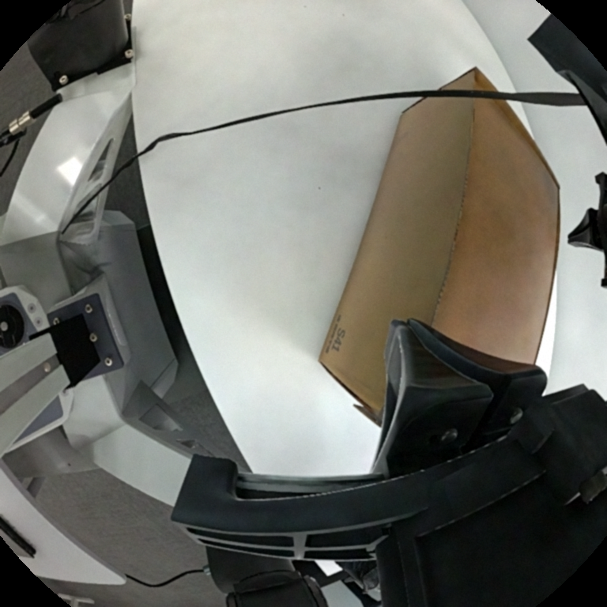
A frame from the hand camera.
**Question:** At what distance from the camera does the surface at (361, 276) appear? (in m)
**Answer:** 0.234 meters

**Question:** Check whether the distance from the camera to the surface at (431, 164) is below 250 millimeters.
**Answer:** yep

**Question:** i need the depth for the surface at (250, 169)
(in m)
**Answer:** 0.213 meters

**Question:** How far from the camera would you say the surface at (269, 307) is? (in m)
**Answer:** 0.238 meters

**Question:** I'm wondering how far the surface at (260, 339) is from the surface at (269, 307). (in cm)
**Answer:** 3.1 centimeters

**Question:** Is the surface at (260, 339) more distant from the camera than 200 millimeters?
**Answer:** yep

